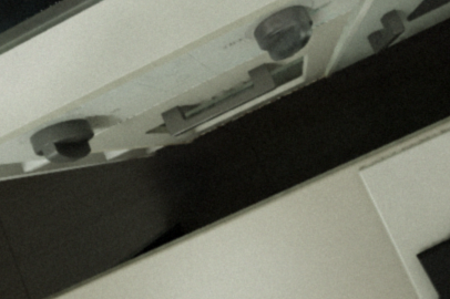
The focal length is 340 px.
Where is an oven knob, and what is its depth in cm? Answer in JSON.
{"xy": [294, 22], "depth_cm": 22.0}
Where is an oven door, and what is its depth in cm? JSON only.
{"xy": [218, 106], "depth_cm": 34.6}
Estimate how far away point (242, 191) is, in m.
0.727
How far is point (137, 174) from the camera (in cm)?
75.5
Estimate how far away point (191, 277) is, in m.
0.295
